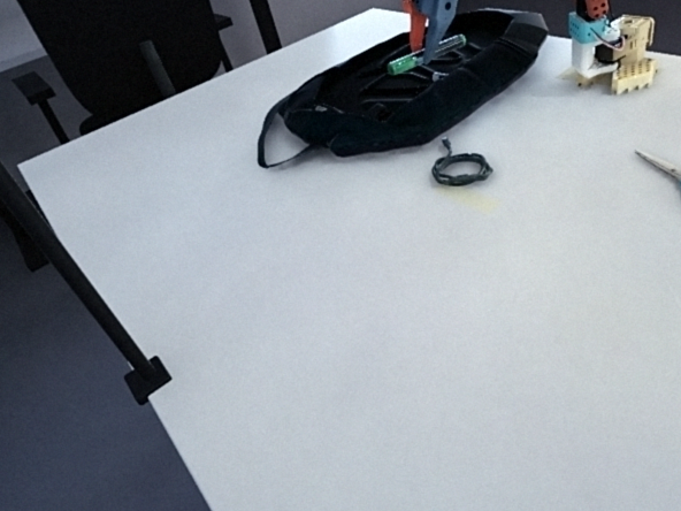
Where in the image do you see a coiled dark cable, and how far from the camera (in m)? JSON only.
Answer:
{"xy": [445, 161], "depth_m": 0.662}

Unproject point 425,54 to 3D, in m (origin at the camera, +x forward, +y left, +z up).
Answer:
(0.697, -0.115, 0.270)

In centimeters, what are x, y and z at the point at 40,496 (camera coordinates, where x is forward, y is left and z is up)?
(137.9, 71.9, -58.2)

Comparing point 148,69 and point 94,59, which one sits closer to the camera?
point 94,59

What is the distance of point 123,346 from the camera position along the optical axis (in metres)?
0.485

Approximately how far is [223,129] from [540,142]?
0.534 meters

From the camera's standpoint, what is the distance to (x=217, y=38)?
1650 mm

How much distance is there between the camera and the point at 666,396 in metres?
0.374

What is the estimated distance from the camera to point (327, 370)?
1.557 ft

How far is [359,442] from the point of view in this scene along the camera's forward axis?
0.413 meters

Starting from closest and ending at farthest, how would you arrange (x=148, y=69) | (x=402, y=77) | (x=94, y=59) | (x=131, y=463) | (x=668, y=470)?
(x=668, y=470) → (x=402, y=77) → (x=131, y=463) → (x=94, y=59) → (x=148, y=69)

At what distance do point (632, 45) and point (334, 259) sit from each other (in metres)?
0.520

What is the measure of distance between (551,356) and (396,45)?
782 millimetres

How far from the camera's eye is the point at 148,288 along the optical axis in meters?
0.631

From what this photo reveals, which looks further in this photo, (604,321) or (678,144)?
(678,144)

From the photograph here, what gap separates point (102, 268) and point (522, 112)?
598 mm

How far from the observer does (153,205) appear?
78.0 cm

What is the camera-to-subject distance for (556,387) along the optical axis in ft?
1.322
